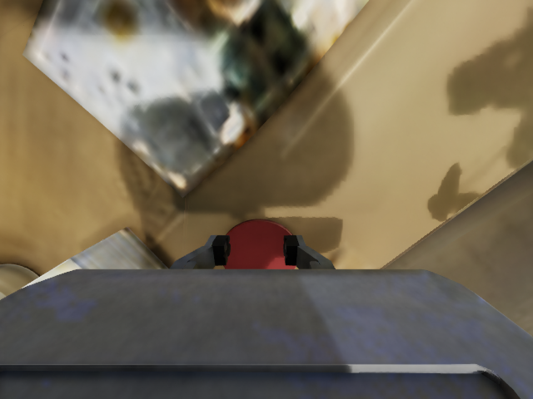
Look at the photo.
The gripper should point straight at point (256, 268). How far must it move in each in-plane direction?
Go 3 mm to the left and 57 mm down.
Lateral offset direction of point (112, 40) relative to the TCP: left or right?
My answer: left.
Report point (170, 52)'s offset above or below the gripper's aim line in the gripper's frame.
The up/down offset of point (170, 52) from the tool axis, in the end effector's frame, is 143 mm up.
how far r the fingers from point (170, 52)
I'd put it at 161 mm.
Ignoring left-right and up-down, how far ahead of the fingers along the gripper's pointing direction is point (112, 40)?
It's 34 mm.
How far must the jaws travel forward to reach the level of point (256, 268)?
I'd say 30 mm.
